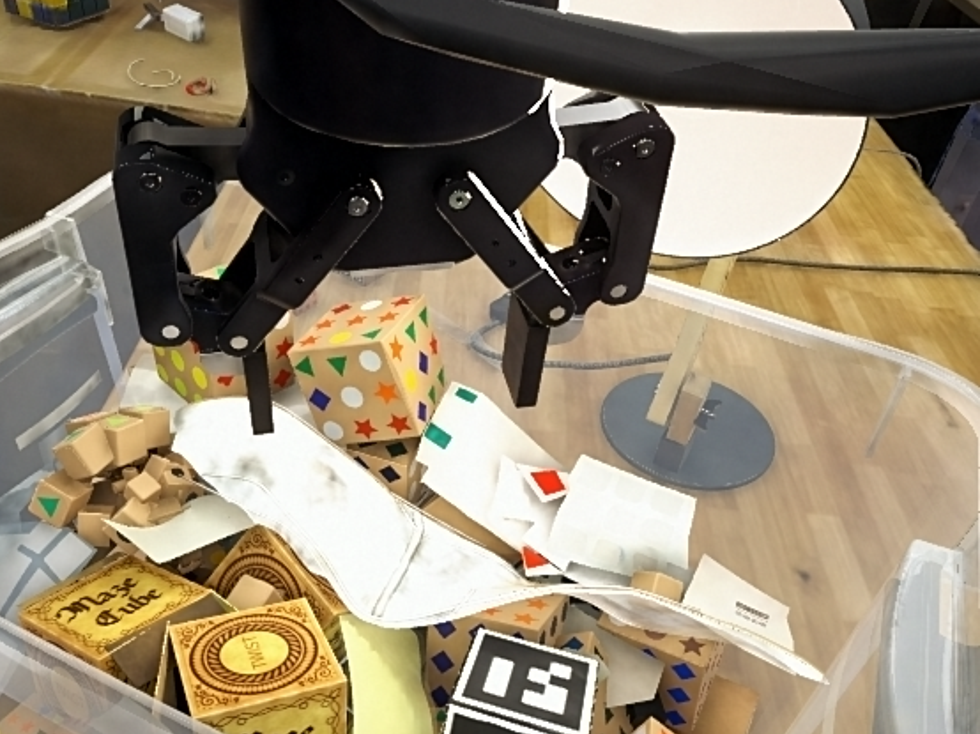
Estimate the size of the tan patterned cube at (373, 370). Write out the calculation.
Real size ≈ 8.0 cm
Endpoints: (299, 380), (442, 361)
Size in the image = √((442 - 299)² + (380 - 361)²) = 144 px
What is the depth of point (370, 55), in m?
0.17
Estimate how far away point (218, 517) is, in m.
0.41
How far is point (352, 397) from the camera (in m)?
0.45
